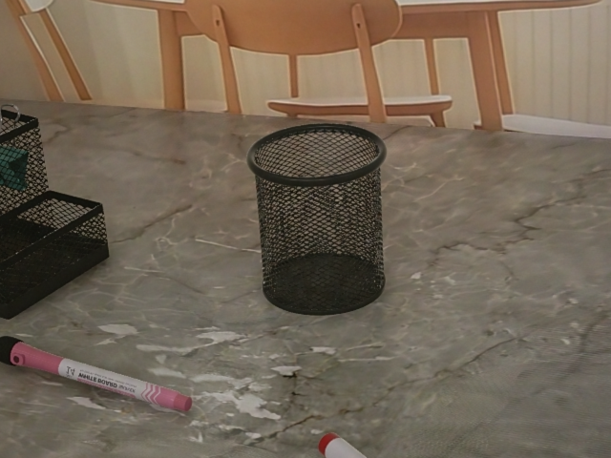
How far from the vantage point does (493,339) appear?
0.93 metres

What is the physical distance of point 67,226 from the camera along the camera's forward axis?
39.55 inches

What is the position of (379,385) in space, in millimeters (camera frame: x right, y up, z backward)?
(43, -92, -883)

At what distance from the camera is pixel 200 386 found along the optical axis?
35.11 inches

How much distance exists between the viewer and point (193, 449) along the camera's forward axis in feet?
2.73

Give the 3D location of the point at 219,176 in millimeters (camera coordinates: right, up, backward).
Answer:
(-67, 41, -1170)

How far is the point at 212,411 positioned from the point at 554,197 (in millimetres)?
359

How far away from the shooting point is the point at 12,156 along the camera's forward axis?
1.03m

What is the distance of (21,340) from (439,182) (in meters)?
0.36

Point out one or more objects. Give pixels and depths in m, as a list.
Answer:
- pink marker (87,375): 0.891 m
- black mesh pen cup (353,274): 0.956 m
- black mesh desk organizer (22,253): 0.973 m

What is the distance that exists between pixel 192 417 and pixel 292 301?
0.13m

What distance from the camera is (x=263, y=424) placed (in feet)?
2.80

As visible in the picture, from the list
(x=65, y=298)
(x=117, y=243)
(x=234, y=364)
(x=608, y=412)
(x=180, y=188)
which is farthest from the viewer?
(x=180, y=188)

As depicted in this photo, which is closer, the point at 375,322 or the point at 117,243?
the point at 375,322

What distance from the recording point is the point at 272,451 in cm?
82.7

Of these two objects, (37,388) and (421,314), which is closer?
(37,388)

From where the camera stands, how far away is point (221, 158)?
3.939 ft

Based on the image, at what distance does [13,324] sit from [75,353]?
6.1 centimetres
